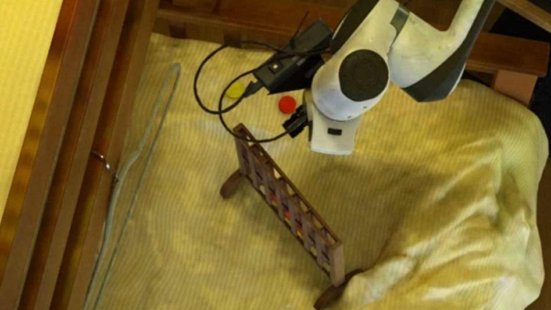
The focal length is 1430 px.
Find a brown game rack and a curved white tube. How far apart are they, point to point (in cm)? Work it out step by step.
Brown game rack: pixel (322, 245), depth ≈ 226.4 cm
Curved white tube: pixel (113, 198), depth ≈ 180.3 cm
Difference in the image plane ≈ 27.1 cm
Depth difference = 226.4 − 180.3 = 46.1 cm
Straight-line distance = √(difference in the image plane² + depth difference²) = √(27.1² + 46.1²) = 53.5 cm
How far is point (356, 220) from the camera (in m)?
2.45
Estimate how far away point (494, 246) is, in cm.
245.4
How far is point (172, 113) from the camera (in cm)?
251.1
